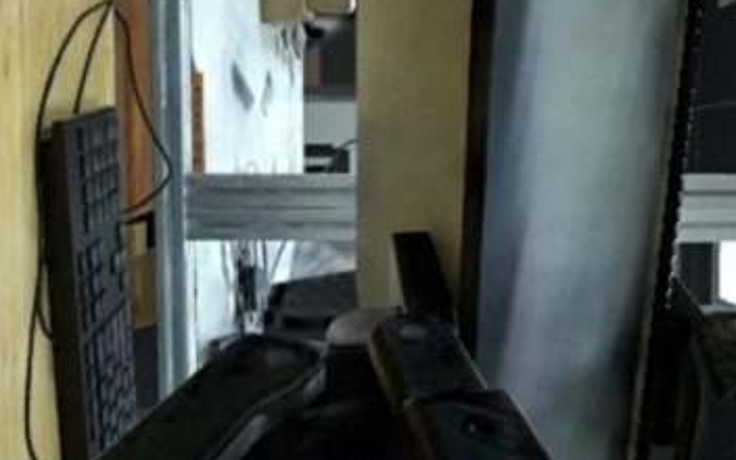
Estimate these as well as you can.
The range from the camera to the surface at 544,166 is 13 centimetres.
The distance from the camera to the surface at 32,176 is 59 centimetres.
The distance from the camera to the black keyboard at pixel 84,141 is 62 centimetres.
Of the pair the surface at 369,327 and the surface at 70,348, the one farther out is the surface at 70,348.
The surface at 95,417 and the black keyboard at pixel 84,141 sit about 19 centimetres from each other.
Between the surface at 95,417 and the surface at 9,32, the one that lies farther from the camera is the surface at 95,417.
